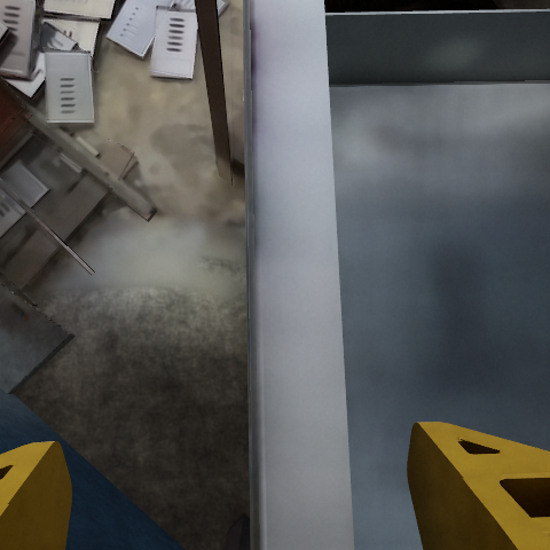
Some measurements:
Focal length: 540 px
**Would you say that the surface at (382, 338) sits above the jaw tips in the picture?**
yes

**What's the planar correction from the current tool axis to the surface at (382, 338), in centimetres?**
right 4.6 centimeters, down 2.5 centimeters

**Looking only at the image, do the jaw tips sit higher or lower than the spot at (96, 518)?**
higher

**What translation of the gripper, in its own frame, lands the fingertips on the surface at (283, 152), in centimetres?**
right 0.7 centimeters, up 5.0 centimeters, forward 1.1 centimeters

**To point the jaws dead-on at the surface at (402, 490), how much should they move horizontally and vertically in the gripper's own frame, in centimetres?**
right 4.9 centimeters, down 5.8 centimeters

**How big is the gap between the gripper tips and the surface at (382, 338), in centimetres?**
8.4 centimeters

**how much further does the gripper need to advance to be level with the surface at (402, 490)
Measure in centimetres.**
3.6 centimeters

